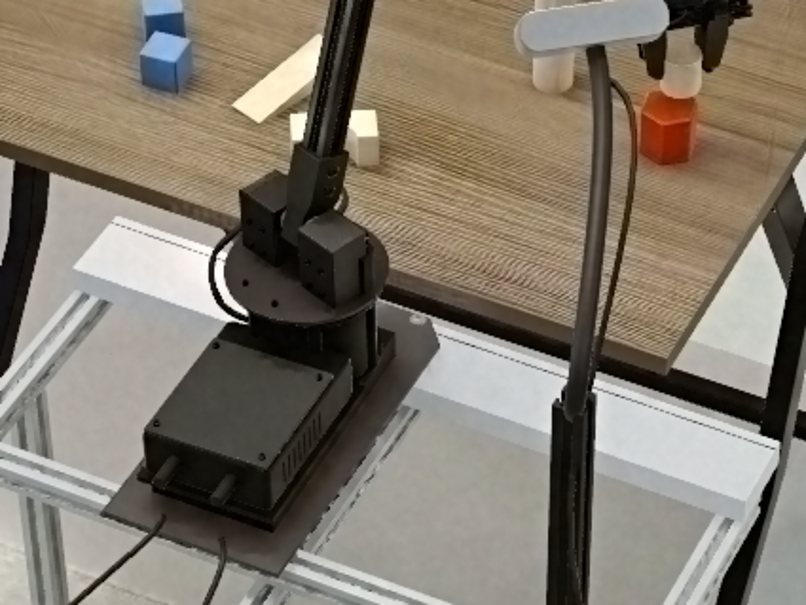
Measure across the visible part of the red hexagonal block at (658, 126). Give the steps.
Real size ≈ 4.0 cm
Endpoints: (639, 125), (695, 130)
Size in the image = √((695 - 639)² + (130 - 125)²) = 56 px
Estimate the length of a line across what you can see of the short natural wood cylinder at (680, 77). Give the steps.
Real size ≈ 4.1 cm
Endpoints: (680, 40), (680, 98)
Size in the image = 98 - 40 = 58 px
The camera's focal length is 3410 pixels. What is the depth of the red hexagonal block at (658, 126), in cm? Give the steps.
Depth = focal length · real size / size in the image = 3410 · 4.0 / 56 = 243.6 cm
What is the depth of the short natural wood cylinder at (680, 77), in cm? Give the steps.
Depth = focal length · real size / size in the image = 3410 · 4.1 / 58 = 241.1 cm
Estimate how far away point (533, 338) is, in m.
3.168
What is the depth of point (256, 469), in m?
2.111
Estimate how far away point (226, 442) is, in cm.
212.3
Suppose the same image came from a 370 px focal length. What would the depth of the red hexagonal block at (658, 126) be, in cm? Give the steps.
Depth = focal length · real size / size in the image = 370 · 4.0 / 56 = 26.4 cm
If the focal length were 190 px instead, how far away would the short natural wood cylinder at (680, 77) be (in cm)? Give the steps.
Depth = focal length · real size / size in the image = 190 · 4.1 / 58 = 13.4 cm
